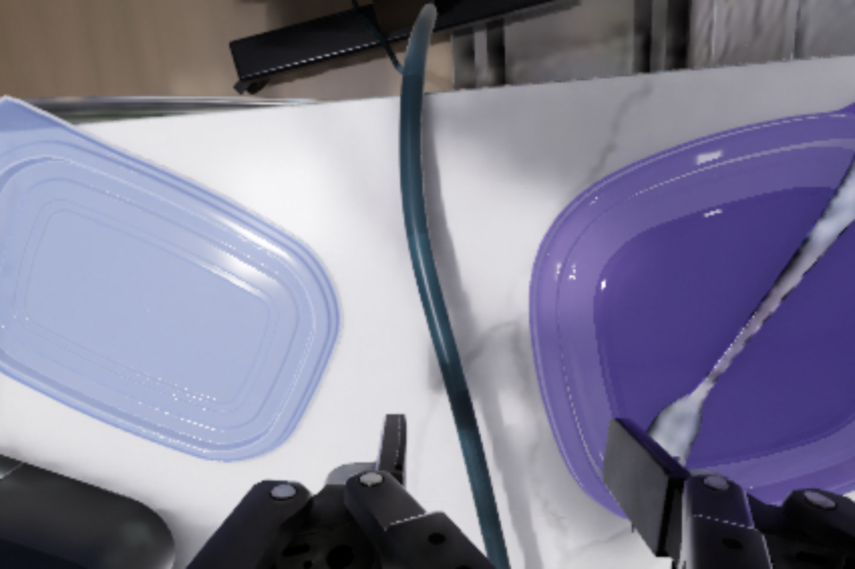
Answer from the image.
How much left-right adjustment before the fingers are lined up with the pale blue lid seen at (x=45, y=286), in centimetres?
Left: 19 centimeters
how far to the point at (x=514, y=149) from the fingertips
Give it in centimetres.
12 centimeters
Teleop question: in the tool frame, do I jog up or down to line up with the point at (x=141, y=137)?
Up
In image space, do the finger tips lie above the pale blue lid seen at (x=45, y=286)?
No
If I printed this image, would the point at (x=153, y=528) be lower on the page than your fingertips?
Yes
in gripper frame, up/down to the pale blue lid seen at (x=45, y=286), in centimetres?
Up: 4 centimeters
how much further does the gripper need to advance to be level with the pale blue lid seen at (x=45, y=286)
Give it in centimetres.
7 centimeters
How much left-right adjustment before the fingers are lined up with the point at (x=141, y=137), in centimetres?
Left: 14 centimeters
